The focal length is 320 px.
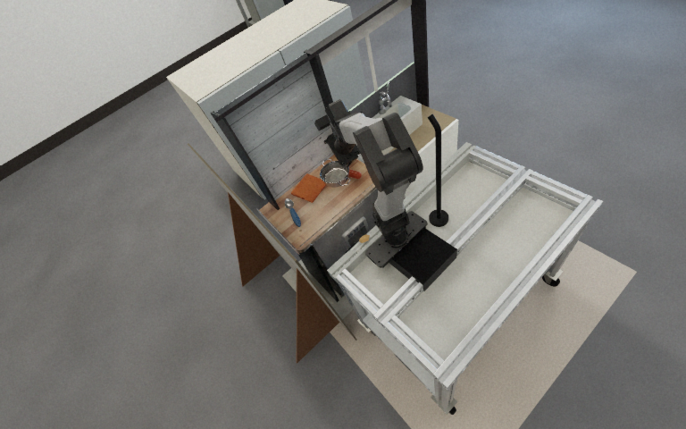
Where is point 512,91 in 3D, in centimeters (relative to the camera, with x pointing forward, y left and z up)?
(196.7, -103.2, 74.9)

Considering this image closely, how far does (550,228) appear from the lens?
3.000ft

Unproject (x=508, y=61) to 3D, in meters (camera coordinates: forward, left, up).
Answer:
(2.149, -1.103, 1.020)

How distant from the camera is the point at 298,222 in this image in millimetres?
1065

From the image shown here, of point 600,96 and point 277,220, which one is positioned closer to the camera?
point 277,220

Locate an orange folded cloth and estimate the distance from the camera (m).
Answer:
(306, 184), 1.161 m

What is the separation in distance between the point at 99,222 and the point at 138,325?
3.162 feet

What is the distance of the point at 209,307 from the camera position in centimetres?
157.6

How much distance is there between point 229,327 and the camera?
1.49 metres

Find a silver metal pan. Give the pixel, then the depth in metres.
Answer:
(328, 172), 1.093 metres

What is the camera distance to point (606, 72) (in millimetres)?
1872

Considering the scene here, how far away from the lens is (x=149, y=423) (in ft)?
4.32

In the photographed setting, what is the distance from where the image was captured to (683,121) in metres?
1.56

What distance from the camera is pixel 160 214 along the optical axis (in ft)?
6.78

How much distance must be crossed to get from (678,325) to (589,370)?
1.134ft

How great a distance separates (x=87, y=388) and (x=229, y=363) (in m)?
0.70

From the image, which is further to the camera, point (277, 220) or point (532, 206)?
point (277, 220)

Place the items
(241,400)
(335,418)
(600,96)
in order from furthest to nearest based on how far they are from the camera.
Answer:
(600,96), (241,400), (335,418)

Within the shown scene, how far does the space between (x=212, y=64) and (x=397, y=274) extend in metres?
1.33
